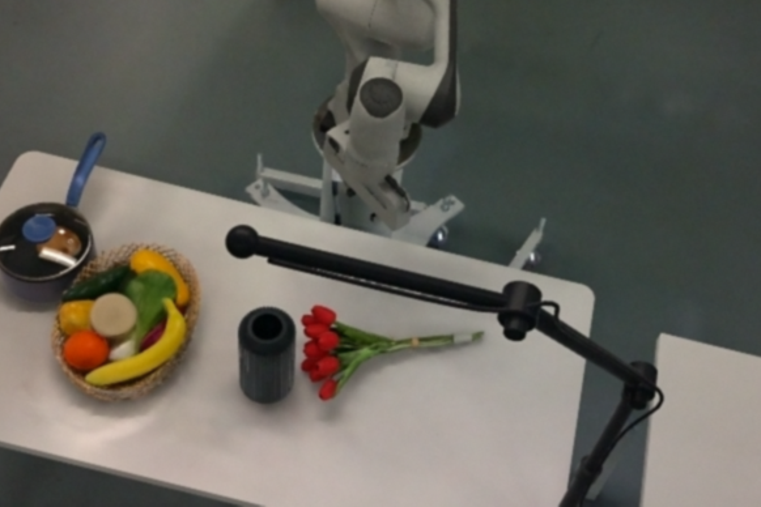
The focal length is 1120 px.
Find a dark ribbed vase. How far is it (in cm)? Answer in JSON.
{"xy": [271, 354], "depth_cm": 188.5}
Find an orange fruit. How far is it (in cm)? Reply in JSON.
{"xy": [83, 352], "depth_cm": 195.1}
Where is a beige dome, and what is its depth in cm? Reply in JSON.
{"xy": [123, 314], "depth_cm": 199.2}
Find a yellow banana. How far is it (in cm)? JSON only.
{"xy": [136, 365], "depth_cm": 196.3}
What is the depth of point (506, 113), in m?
3.523
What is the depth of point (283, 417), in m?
2.016
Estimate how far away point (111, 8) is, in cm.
356.1
